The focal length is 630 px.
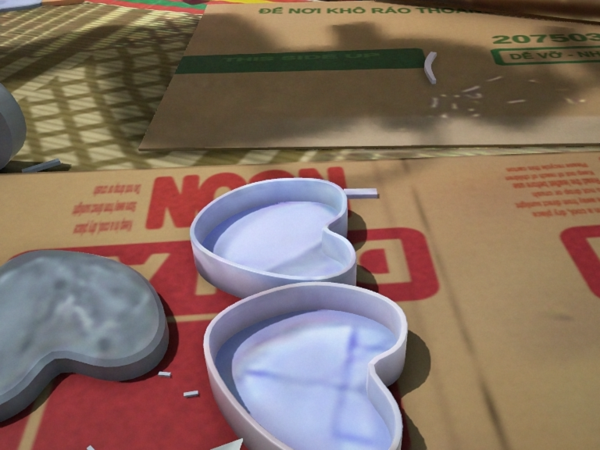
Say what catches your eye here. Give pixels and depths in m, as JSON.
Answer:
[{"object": "white heart mould", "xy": [249, 258], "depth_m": 0.296}]

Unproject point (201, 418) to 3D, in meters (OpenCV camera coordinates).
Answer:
(-0.036, 0.071, 0.233)

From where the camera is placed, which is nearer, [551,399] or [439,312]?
[551,399]

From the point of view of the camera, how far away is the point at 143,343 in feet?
0.82

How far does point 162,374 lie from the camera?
0.25 meters

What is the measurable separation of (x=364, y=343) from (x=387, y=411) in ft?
0.13

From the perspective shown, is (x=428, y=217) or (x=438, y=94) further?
(x=438, y=94)

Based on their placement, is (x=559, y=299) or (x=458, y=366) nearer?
(x=458, y=366)

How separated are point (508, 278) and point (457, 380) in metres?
0.07

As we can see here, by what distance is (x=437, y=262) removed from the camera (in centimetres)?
29.6

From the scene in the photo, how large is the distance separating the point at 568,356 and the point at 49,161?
1.013ft

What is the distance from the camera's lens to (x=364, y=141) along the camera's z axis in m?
0.39

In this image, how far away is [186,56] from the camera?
512 millimetres

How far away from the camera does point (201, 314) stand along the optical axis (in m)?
0.28

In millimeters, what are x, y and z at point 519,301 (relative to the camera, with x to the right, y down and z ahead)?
(95, 33, 273)

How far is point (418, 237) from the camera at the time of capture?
311mm

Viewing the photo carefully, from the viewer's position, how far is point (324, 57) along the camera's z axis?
0.50m

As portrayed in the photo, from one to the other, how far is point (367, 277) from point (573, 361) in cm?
9.1
